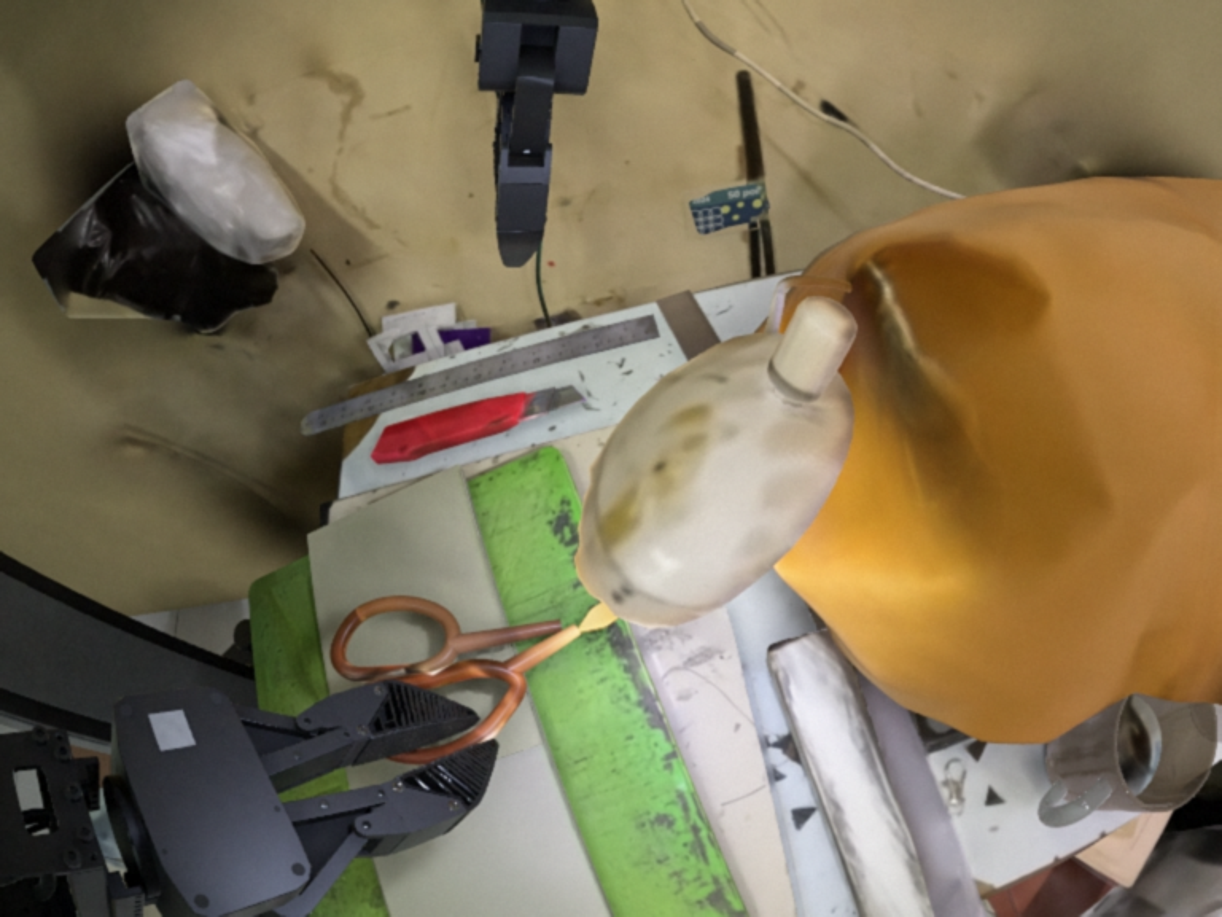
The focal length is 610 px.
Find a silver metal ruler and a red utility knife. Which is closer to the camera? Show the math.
Silver metal ruler: pixel (361, 403), depth ≈ 49.6 cm
Red utility knife: pixel (471, 425), depth ≈ 44.0 cm
Depths: 44.0 < 49.6
Closer to the camera: red utility knife
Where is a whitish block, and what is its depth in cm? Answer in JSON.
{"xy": [861, 782], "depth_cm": 24.6}
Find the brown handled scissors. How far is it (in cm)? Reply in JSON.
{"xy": [436, 675], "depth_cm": 28.1}
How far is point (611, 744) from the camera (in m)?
0.302
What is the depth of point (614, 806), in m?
0.285
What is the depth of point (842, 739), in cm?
25.9
